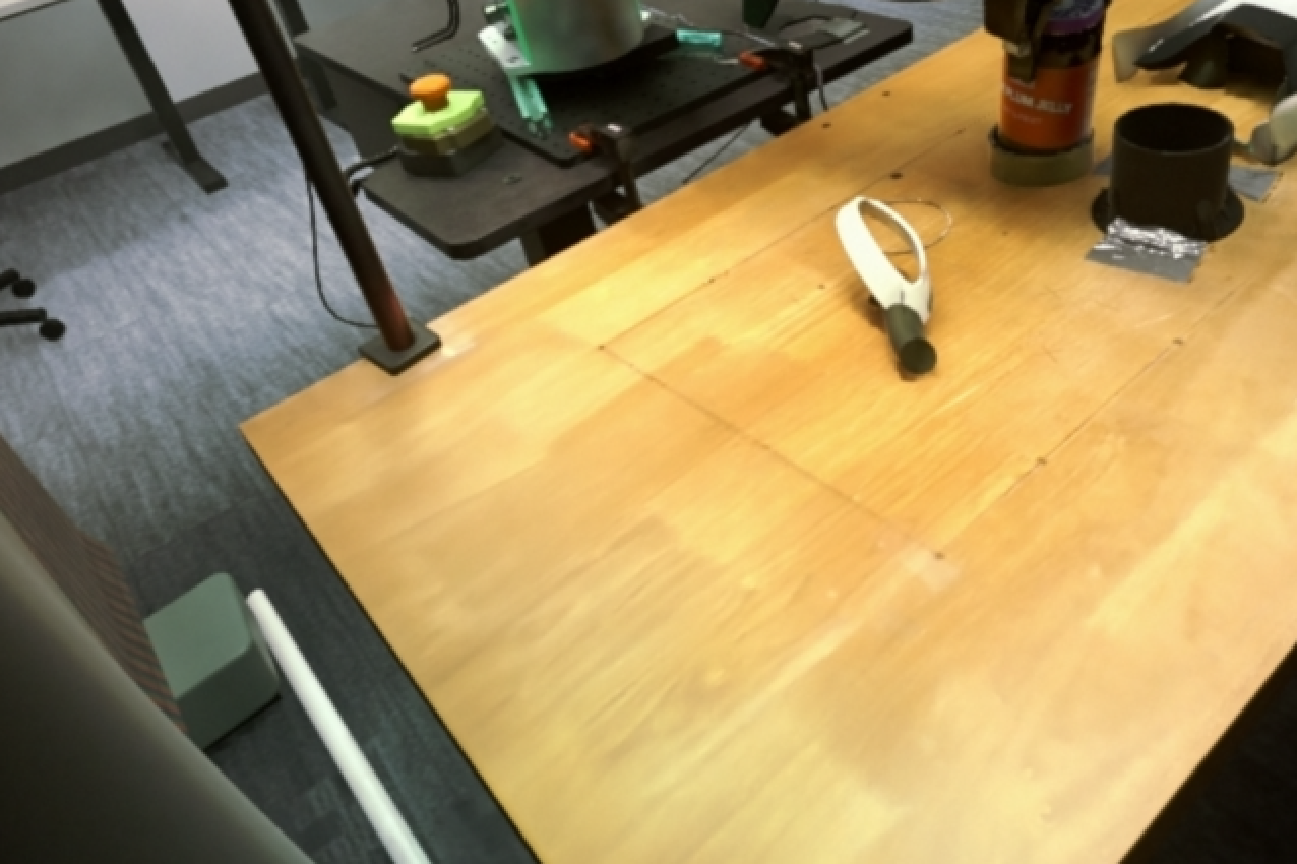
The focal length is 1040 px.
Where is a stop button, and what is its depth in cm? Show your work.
Location: (448, 137)
Endpoints: (414, 83), (465, 172)
Size in the image = sqrt((465 - 414)^2 + (172 - 83)^2) = 103 px
Actual size: about 10.2 cm
Depth = focal length * actual size / size in the image = 1040 * 10.2 / 103 = 103.0 cm
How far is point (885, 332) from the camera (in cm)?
69.4
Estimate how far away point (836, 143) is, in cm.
94.5
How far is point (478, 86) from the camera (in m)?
1.250
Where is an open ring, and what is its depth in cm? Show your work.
Location: (1050, 165)
Endpoints: (988, 153), (1095, 158)
Size in the image = sqrt((1095 - 988)^2 + (158 - 153)^2) = 107 px
Actual size: about 8.3 cm
Depth = focal length * actual size / size in the image = 1040 * 8.3 / 107 = 80.7 cm
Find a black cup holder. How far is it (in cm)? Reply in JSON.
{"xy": [1169, 188], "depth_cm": 70.5}
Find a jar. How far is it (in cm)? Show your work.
Location: (1066, 118)
Endpoints: (1000, 84), (1097, 91)
Size in the image = sqrt((1097 - 1000)^2 + (91 - 84)^2) = 97 px
Actual size: about 7.1 cm
Depth = focal length * actual size / size in the image = 1040 * 7.1 / 97 = 76.1 cm
